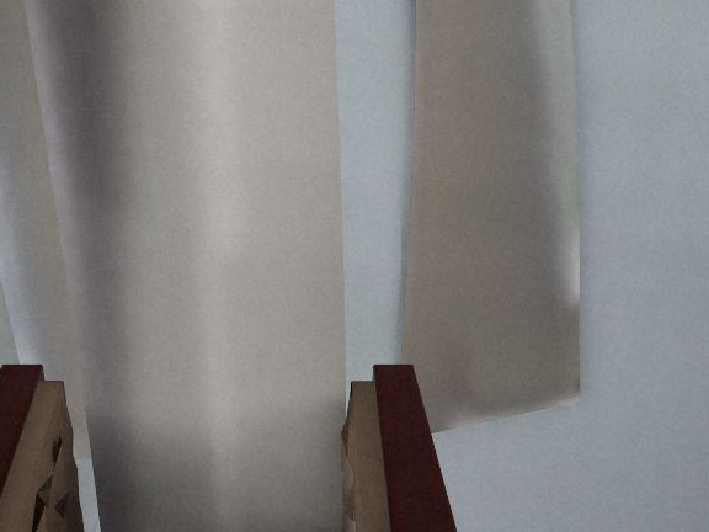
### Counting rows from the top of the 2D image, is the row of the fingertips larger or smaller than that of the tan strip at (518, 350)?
larger

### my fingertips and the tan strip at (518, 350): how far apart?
150 mm

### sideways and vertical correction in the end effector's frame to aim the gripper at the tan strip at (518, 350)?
57 mm to the right / 69 mm down

